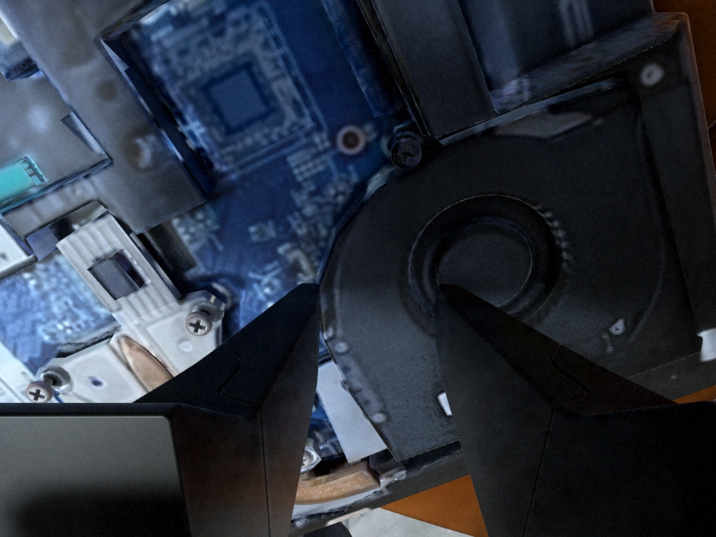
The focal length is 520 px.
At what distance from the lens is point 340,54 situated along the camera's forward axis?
107 mm

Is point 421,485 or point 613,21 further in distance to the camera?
point 421,485

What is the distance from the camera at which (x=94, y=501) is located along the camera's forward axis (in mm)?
39

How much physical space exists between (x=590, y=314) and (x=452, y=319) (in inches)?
1.95

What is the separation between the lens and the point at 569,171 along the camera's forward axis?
11.1 centimetres

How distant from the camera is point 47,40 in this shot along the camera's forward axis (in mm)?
95

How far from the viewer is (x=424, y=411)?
13.7 centimetres

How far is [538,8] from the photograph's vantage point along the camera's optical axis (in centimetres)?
11.0

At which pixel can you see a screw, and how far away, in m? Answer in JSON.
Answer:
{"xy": [403, 156], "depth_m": 0.102}

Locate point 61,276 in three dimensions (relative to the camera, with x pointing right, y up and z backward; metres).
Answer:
(-0.073, -0.002, -0.126)

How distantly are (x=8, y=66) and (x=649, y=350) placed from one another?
0.156m

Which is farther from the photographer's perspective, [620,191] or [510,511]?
[620,191]

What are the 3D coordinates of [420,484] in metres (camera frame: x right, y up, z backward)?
(0.019, -0.064, -0.153)

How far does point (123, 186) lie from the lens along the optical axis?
0.107 m

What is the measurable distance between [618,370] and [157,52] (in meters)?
0.132

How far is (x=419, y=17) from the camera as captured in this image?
0.301 ft

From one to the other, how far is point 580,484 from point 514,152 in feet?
0.235

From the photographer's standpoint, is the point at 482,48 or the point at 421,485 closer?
the point at 482,48
